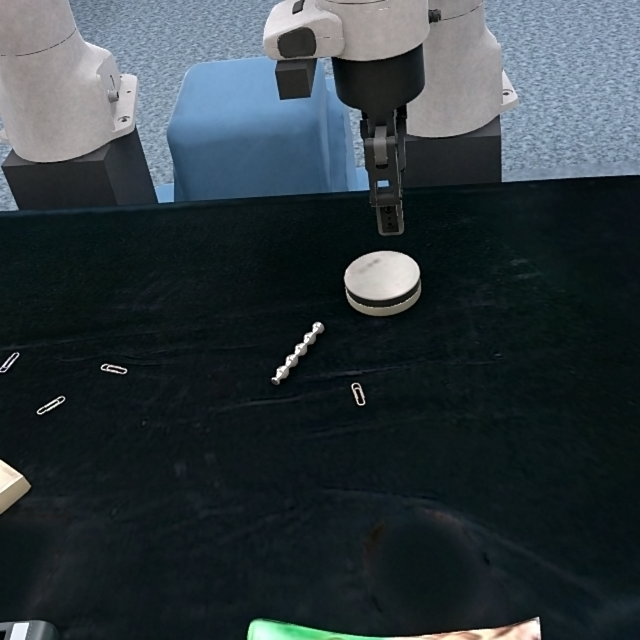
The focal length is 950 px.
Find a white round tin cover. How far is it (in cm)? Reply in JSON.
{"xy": [361, 281], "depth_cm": 91.5}
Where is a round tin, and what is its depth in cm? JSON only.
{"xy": [395, 307], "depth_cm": 90.5}
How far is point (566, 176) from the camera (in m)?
2.253
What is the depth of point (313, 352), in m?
0.886
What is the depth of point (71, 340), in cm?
94.5
